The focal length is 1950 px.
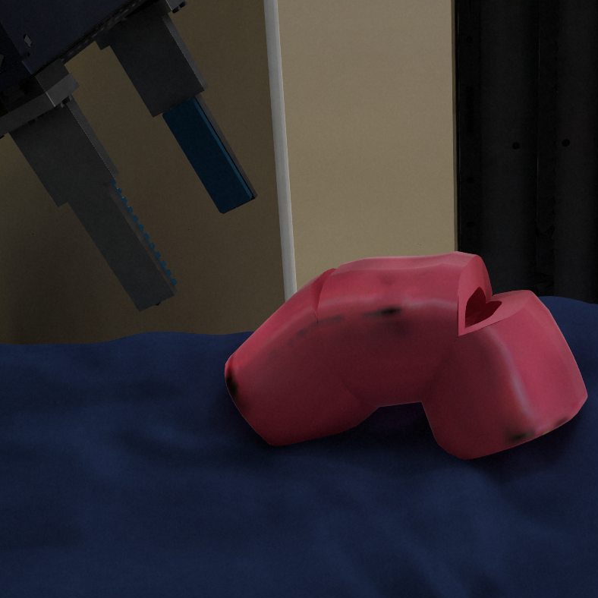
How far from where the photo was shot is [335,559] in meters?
0.733

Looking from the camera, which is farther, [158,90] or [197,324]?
[197,324]

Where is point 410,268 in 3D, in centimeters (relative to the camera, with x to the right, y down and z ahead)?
(4.6, -1.3, 79.9)

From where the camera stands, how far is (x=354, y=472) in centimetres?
78.3

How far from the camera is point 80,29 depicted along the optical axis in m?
0.714

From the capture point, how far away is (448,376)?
0.776m

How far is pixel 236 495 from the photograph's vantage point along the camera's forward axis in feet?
2.532

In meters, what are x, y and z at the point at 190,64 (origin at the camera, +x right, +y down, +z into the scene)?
(-0.044, -0.096, 0.799)

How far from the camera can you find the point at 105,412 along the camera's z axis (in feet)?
2.705

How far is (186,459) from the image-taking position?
791 mm

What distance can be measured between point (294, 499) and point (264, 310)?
128.2 centimetres

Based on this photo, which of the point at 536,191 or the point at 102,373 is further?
the point at 536,191

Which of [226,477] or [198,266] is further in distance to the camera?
[198,266]

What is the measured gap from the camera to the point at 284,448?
2.615 feet

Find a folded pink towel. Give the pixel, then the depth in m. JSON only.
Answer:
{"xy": [524, 370], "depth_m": 0.772}

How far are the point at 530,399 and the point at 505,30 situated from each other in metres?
0.784

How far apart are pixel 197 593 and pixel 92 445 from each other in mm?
107

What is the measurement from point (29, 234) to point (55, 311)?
9.0 cm
